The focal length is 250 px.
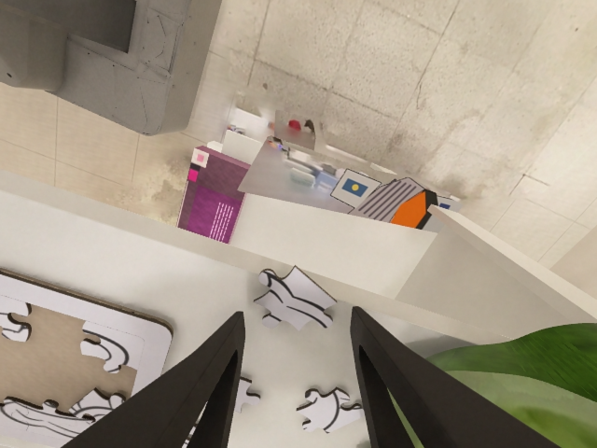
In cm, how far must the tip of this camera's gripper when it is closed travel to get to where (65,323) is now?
11.1

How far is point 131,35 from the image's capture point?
662 millimetres

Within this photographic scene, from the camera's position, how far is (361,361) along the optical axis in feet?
0.306

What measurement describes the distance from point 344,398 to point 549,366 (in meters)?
0.092

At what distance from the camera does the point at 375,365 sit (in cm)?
7.8

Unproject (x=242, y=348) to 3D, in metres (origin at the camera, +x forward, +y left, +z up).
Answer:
(0.104, 0.023, -0.051)

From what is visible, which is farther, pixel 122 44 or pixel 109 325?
pixel 122 44

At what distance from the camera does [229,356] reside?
87mm

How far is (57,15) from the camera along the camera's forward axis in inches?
18.62

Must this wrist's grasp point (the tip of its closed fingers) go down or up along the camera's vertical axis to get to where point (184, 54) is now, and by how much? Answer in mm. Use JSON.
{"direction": "up", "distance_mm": 507}

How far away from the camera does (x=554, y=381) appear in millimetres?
94

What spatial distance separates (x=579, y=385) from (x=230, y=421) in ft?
0.409

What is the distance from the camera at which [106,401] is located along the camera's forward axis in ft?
0.458

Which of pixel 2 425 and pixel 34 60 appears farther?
pixel 34 60

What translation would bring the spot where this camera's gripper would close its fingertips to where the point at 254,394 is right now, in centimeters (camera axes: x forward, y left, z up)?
(3.0, 2.4, -5.2)

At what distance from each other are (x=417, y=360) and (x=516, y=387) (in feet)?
0.221

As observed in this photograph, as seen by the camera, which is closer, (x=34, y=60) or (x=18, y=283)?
(x=18, y=283)

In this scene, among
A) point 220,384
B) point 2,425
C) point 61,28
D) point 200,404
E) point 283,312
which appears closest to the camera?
point 200,404

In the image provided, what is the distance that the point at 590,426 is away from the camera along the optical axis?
0.271 feet

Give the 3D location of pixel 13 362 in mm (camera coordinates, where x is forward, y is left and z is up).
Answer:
(133, 149, -72)

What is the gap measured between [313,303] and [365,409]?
0.041 metres

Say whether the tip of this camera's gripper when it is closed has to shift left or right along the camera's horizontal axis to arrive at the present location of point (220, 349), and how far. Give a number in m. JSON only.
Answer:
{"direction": "left", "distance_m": 0.023}

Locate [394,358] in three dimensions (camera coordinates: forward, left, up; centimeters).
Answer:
(6.6, -2.5, -3.5)

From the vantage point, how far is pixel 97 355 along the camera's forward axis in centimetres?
12.7

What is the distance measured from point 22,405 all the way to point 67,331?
0.070 meters

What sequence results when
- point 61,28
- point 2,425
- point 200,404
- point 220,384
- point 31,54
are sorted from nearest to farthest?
point 200,404, point 220,384, point 2,425, point 61,28, point 31,54

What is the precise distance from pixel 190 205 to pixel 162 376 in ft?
1.729
